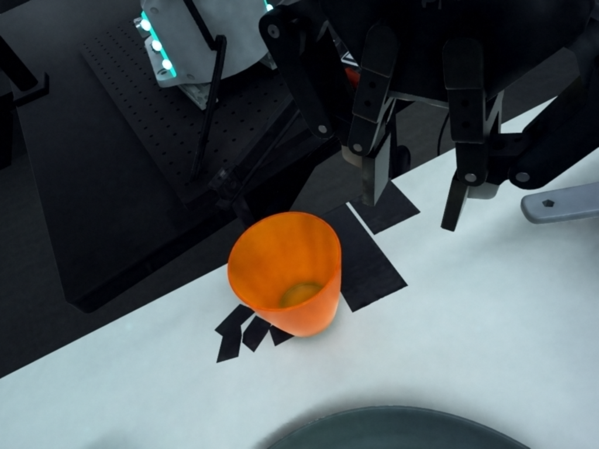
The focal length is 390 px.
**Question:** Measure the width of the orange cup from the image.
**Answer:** I'd estimate 7.6 centimeters.

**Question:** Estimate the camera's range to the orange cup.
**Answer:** 30.9 centimeters, roughly.

